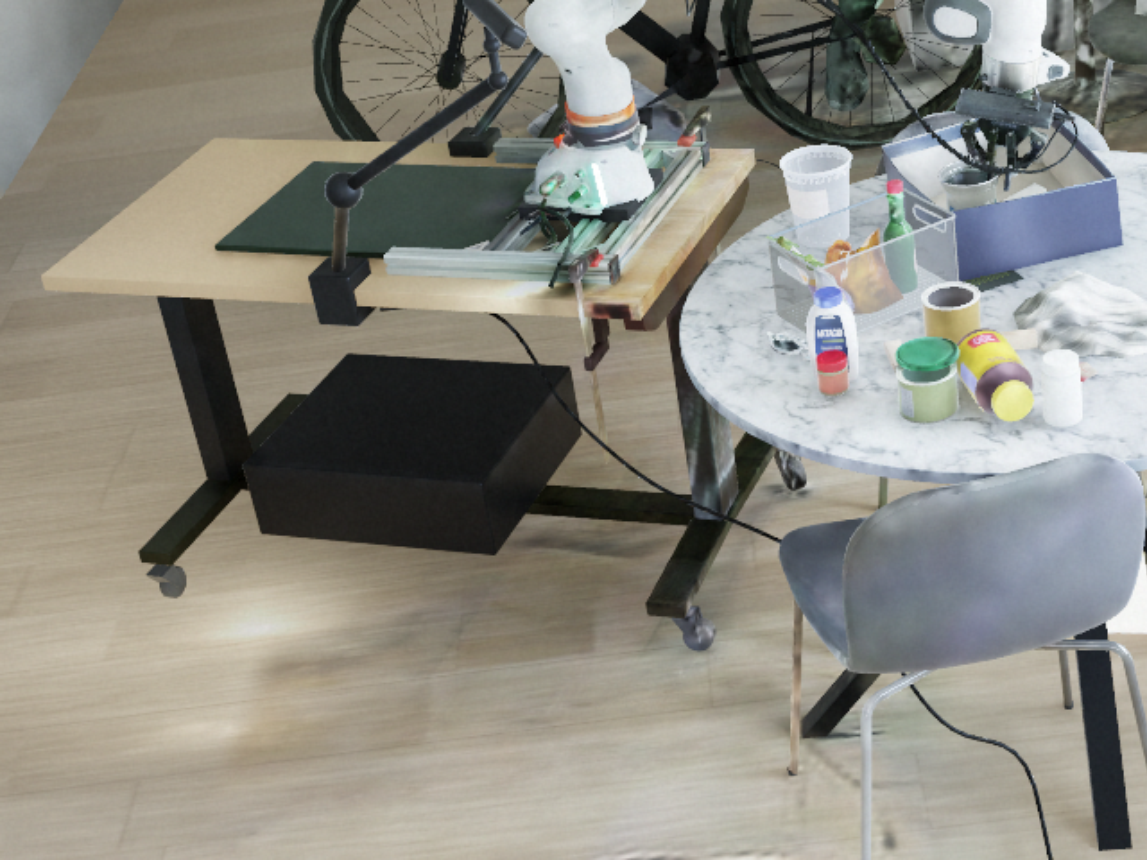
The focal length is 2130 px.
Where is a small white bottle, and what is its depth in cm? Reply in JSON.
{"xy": [1054, 404], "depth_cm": 284.1}
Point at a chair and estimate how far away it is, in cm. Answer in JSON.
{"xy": [975, 592], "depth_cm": 277.2}
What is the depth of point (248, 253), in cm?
377.6
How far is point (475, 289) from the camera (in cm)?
353.3
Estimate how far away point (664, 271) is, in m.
3.510
